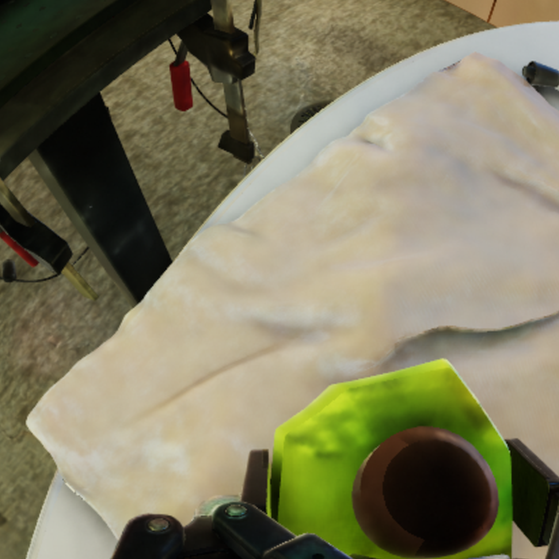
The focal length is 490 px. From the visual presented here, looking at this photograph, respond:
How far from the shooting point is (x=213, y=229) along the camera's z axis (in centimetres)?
25.4

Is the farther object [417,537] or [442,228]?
[442,228]

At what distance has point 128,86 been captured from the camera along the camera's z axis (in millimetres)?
1346

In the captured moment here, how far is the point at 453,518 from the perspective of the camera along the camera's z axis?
0.329 ft

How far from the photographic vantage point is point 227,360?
0.752ft

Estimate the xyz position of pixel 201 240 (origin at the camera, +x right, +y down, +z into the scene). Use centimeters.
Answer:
(-4.0, -2.0, 25.0)

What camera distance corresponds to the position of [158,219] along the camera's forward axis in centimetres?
112.2

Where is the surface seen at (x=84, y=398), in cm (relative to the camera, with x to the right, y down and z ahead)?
(-9.5, 5.5, 21.7)

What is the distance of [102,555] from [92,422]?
0.213 ft

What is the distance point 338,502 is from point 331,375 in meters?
0.094

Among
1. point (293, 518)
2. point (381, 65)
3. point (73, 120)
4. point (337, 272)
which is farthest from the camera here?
point (381, 65)

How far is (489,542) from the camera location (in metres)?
0.123

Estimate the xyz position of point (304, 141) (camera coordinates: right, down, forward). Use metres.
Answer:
(0.016, -0.086, 0.295)

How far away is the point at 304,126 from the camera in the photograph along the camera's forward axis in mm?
300

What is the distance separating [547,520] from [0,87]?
1.266ft

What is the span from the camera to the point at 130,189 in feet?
1.745

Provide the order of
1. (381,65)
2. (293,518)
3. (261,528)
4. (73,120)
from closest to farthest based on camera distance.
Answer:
1. (261,528)
2. (293,518)
3. (73,120)
4. (381,65)

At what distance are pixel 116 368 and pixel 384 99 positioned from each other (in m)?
0.240

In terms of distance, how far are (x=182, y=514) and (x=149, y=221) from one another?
46.6cm

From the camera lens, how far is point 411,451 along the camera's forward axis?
0.107 meters

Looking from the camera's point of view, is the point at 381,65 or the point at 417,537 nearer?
the point at 417,537

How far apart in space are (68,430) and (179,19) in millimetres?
307

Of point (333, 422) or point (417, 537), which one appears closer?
point (417, 537)
